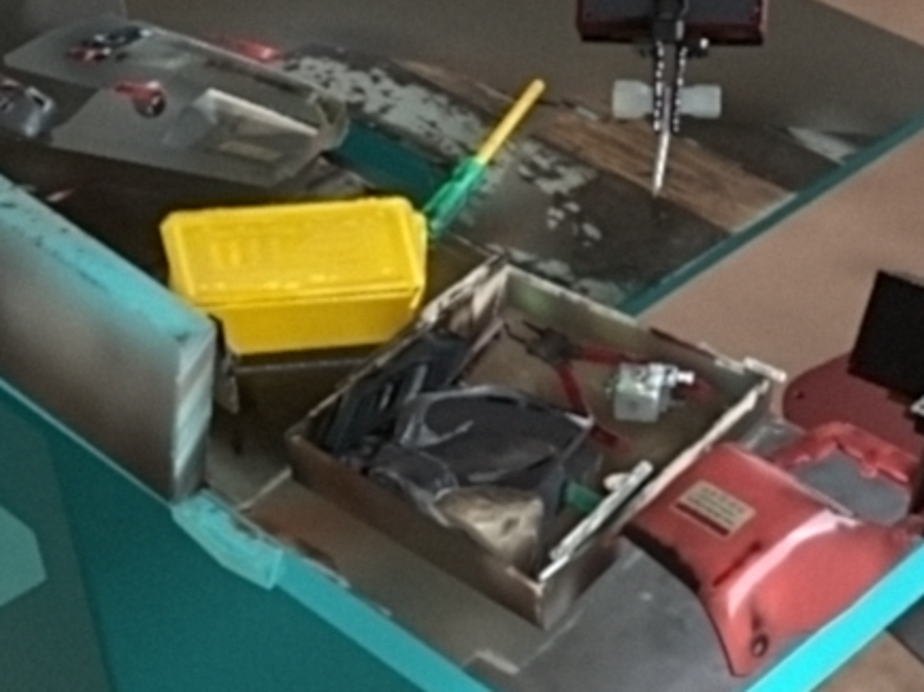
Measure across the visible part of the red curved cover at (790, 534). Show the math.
Real size ~ 13.6 cm
Edges: (711, 449), (856, 604)
Apparent size = sqrt((856 - 711)**2 + (604 - 449)**2) = 212 px
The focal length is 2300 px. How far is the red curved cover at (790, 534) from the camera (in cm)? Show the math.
Distance = focal length * real size / apparent size = 2300 * 13.6 / 212 = 147.5 cm
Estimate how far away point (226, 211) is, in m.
1.848
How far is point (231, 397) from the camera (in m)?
1.737
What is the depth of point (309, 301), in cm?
177.9
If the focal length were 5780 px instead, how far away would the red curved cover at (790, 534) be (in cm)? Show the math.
Distance = focal length * real size / apparent size = 5780 * 13.6 / 212 = 370.8 cm
